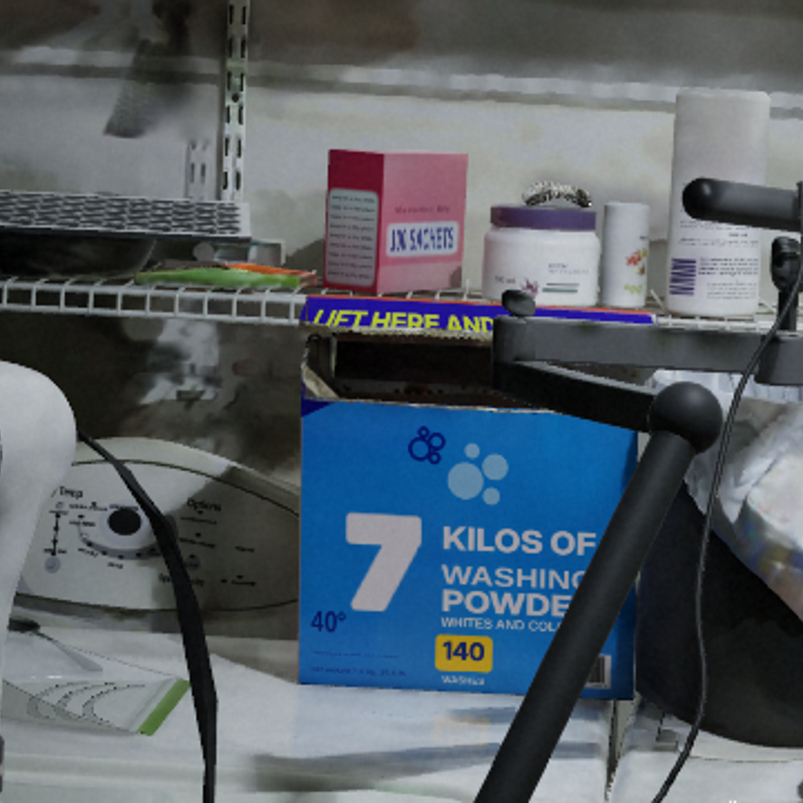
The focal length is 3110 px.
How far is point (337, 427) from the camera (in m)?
2.538
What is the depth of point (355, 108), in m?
3.046
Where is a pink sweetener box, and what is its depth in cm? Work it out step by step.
Position in the image: (375, 215)
Endpoints: (391, 292), (398, 149)
Apparent size = sqrt((398 - 391)**2 + (292 - 149)**2) = 143 px
Actual size ~ 12.9 cm
Distance from the camera = focal length * actual size / apparent size = 3110 * 12.9 / 143 = 280.6 cm
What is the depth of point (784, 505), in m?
2.368
